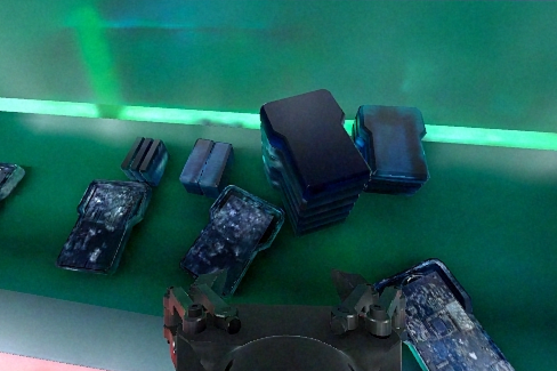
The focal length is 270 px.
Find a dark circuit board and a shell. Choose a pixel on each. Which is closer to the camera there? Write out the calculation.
Dark circuit board: pixel (231, 239), depth ≈ 37.9 cm
Shell: pixel (329, 145), depth ≈ 30.5 cm
Depths: 30.5 < 37.9
Answer: shell
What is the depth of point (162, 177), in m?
0.47
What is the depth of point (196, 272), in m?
0.36
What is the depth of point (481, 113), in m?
0.50
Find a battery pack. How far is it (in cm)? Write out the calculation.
Position in the image: (199, 162)
Opposite edges: (190, 192), (201, 138)
Size in the image = √((201 − 190)² + (192 − 138)²) = 55 px
True size ≈ 9.3 cm
Distance from the camera = focal length × true size / size in the image = 270 × 9.3 / 55 = 45.7 cm
